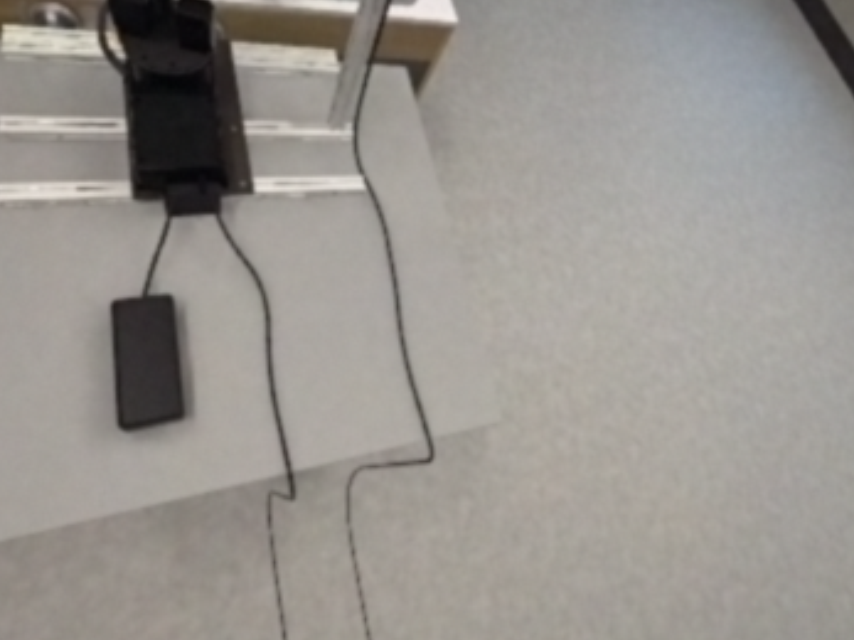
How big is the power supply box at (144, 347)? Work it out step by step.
Actual size: about 12.9 cm
Opposite edges: (140, 298), (152, 428)
Apparent size = sqrt((152 - 140)^2 + (428 - 298)^2) = 131 px
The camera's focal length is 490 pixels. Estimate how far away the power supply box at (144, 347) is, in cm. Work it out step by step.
Distance = focal length * actual size / apparent size = 490 * 12.9 / 131 = 48.3 cm
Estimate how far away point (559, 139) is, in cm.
172.9
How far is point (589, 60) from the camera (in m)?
1.951
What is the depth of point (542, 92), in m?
1.792
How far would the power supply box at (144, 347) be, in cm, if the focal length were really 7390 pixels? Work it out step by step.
Distance = focal length * actual size / apparent size = 7390 * 12.9 / 131 = 727.7 cm
